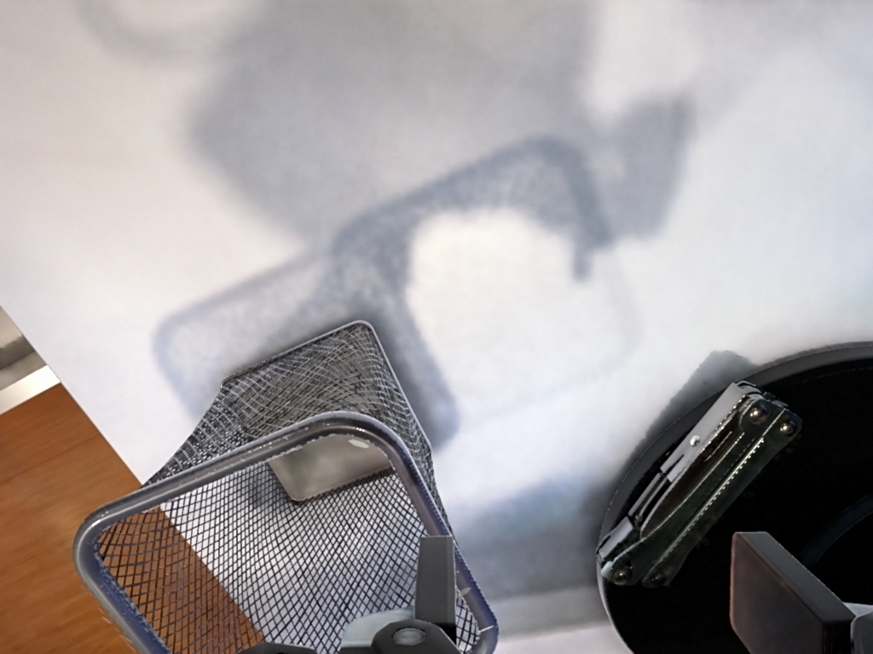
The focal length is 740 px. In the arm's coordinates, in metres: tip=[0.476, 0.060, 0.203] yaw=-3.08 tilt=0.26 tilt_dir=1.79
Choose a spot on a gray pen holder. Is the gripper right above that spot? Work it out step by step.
Gray pen holder: pixel (361, 426)
Where the gripper would land: (503, 323)
Offset right in the image ~ -0.050 m
Offset up in the image ~ 0.016 m (measured in the arm's xy plane; from this camera angle, the point appears below the landing spot)
Image right, in the arm's axes = (cos(yaw), sin(yaw)) = (cos(-3.08), sin(-3.08)) = (-0.998, -0.062)
Image up, in the arm's axes = (-sin(yaw), cos(yaw)) = (0.062, -0.998)
Move = offset right * image right + offset up * image up = -0.050 * (-0.998, -0.062) + 0.016 * (0.062, -0.998) = (0.051, -0.013) m
New position = tip + move = (0.476, 0.060) + (0.051, -0.013) = (0.527, 0.047) m
Distance to move = sqrt(0.051**2 + (-0.013)**2) = 0.053 m
Lined up (within 0.02 m)? 0.053 >= 0.02, so no
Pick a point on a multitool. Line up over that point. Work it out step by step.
Multitool: pixel (701, 500)
Where the gripper would land: (503, 323)
Offset right in the image ~ 0.077 m
Offset up in the image ~ -0.066 m
Image right, in the arm's axes = (cos(yaw), sin(yaw)) = (cos(-3.08), sin(-3.08)) = (-0.998, -0.062)
Image up, in the arm's axes = (-sin(yaw), cos(yaw)) = (0.062, -0.998)
Move = offset right * image right + offset up * image up = 0.077 * (-0.998, -0.062) + (-0.066) * (0.062, -0.998) = (-0.081, 0.061) m
New position = tip + move = (0.476, 0.060) + (-0.081, 0.061) = (0.395, 0.121) m
Distance to move = sqrt((-0.081)**2 + 0.061**2) = 0.101 m
Lined up before moving (within 0.02 m)? 0.101 >= 0.02, so no
